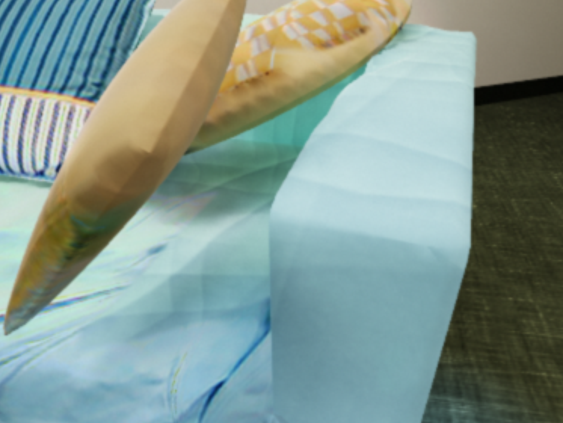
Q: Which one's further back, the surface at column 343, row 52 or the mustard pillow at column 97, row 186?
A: The surface at column 343, row 52.
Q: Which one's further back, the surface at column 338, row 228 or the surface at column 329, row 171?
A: The surface at column 329, row 171.
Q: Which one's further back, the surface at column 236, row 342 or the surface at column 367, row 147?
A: The surface at column 236, row 342.
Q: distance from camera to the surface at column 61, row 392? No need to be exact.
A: Roughly 49 cm.
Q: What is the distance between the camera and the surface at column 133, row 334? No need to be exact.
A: Roughly 54 cm.
